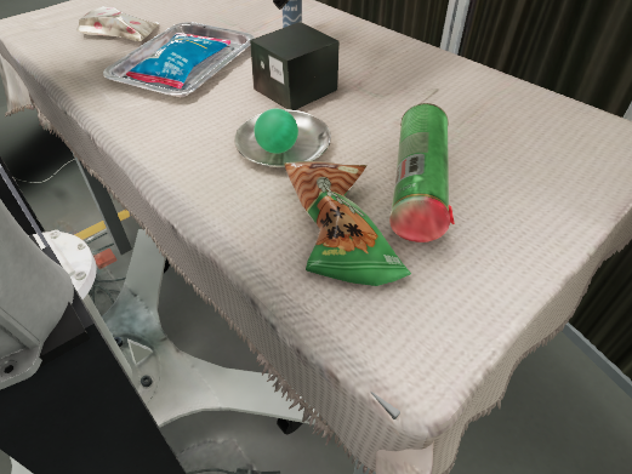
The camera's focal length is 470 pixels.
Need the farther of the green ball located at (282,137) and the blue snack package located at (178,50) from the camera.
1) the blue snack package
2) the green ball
1
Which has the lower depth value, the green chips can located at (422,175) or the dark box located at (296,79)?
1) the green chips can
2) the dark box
1
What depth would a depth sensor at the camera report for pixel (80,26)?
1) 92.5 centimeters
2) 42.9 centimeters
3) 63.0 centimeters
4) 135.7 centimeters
1
